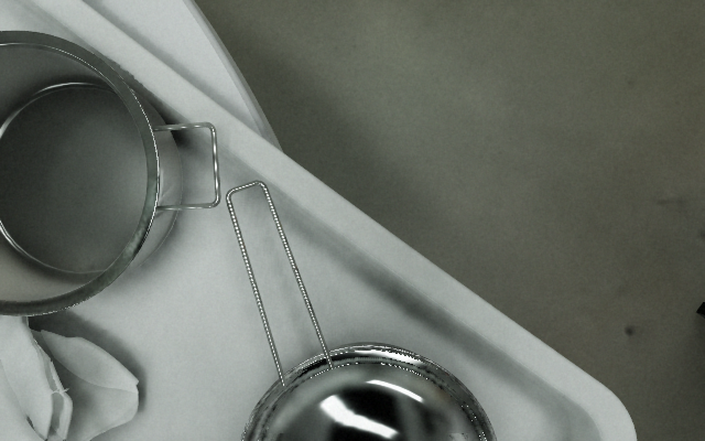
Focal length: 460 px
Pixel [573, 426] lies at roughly 0.190m from the camera.
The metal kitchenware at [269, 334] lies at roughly 0.171m from the camera.
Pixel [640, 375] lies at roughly 0.940m from the camera.
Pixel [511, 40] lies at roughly 0.919m from the camera.
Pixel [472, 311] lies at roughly 0.171m from the camera.
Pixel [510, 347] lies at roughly 0.171m from the camera.
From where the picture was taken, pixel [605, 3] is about 0.915m away.
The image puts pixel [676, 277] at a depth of 0.932m.
